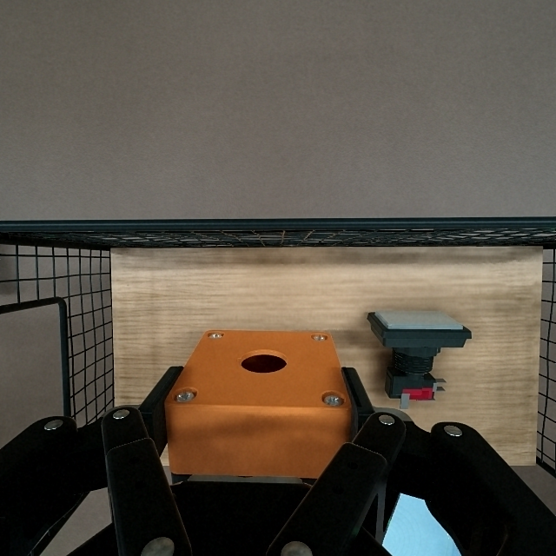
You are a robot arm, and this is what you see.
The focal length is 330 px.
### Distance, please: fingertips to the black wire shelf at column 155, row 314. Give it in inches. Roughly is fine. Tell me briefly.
Around 4 inches to the black wire shelf.

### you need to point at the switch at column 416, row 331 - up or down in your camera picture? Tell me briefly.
Go up to aim at the switch.

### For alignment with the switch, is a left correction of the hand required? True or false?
False

